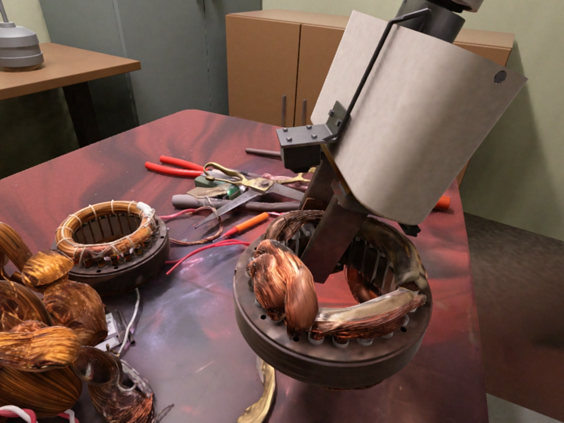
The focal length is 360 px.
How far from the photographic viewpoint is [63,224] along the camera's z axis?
1.239 feet

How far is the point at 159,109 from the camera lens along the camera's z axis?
151.1 cm

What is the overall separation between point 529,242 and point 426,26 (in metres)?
1.886

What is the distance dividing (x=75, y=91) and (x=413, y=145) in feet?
4.807

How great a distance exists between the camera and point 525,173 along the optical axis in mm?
1660

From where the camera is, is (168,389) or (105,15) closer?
(168,389)

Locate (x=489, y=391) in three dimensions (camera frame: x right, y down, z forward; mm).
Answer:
(621, 540, 1066)

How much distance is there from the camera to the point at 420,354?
13.25 inches

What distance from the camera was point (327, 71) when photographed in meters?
1.416

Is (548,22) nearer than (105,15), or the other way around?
(105,15)

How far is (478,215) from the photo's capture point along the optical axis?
1858 millimetres

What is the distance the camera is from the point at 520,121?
157.5cm

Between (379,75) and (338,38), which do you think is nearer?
(379,75)

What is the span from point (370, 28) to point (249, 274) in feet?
0.551

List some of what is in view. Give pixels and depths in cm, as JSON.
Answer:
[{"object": "scissors", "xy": [272, 185], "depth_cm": 53.5}, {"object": "red handled pliers", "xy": [197, 172], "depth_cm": 58.9}, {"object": "motor stator", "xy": [354, 337], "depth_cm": 19.0}, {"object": "red white twisted cord", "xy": [30, 419], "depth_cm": 22.9}]

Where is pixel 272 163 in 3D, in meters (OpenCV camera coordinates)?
(-0.017, -0.089, 0.656)

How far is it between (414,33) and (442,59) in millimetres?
29

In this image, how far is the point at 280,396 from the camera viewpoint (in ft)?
0.976
